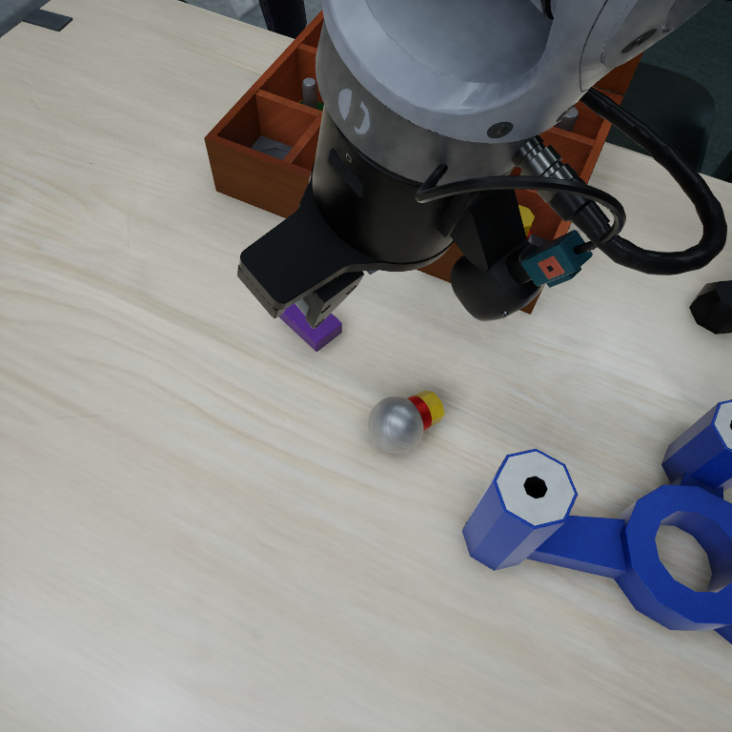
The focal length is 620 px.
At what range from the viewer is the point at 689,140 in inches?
30.15

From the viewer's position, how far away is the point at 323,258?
0.243 metres

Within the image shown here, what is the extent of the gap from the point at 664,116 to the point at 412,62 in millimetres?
765

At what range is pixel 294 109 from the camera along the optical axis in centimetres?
46.3

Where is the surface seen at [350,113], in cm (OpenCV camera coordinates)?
(-0.5, -7.3, 18.1)

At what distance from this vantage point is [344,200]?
22.5 centimetres

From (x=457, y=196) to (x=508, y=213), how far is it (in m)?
0.025

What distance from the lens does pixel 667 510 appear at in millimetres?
339

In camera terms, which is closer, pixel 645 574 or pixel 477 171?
pixel 477 171

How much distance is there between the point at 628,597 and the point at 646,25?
0.306m

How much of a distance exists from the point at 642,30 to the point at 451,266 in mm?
313

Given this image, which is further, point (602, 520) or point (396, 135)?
point (602, 520)

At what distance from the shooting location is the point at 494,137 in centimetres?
16.8

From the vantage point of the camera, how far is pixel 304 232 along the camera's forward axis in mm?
245

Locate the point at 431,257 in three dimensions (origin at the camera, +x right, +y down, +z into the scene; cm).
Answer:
(2.7, -4.4, 25.6)

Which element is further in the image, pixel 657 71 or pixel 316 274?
pixel 657 71

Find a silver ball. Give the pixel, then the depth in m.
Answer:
(397,434), 0.355 m

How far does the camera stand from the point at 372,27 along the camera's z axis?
16.0 centimetres
